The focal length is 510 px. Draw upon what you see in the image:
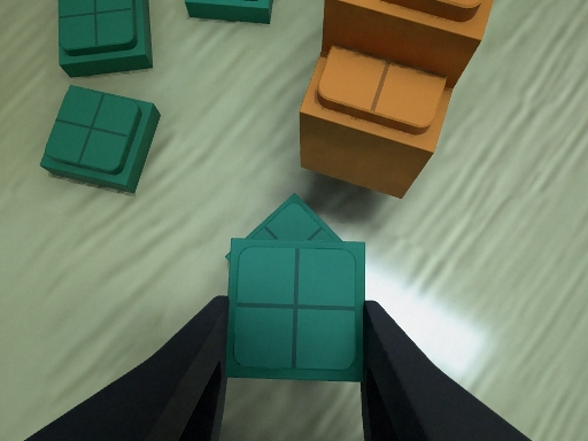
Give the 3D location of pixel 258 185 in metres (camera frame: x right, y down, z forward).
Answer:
(-0.013, -0.013, 0.182)

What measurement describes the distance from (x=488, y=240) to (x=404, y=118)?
0.278 feet

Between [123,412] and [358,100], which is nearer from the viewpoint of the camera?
[123,412]

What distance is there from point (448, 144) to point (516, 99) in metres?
0.032

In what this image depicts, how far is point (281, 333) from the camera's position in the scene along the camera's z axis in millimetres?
110

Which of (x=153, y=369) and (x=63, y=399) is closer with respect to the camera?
(x=153, y=369)

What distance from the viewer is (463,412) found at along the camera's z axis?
0.225ft

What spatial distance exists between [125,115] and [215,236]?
5.1cm

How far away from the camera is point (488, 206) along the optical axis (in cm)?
17.8

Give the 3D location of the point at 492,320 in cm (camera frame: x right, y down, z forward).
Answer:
(6.6, 3.4, 16.9)

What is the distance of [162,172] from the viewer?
0.184 meters

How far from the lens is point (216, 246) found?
6.96 inches

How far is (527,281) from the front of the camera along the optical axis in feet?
0.565

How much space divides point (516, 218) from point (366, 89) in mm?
95

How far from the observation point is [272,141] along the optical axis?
0.186m

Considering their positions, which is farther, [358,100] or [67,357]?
[67,357]

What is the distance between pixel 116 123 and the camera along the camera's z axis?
6.79 inches
